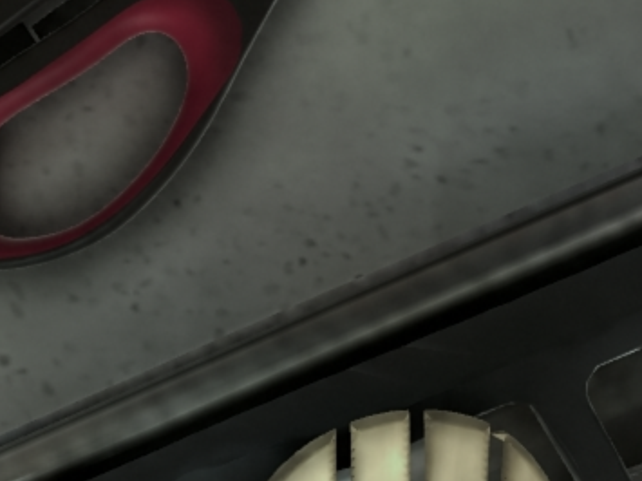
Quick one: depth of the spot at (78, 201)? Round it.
19 cm
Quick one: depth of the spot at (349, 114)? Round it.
19 cm
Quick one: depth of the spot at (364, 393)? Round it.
16 cm
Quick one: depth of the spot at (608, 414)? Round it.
23 cm
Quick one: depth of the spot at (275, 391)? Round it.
19 cm
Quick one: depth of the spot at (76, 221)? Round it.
19 cm
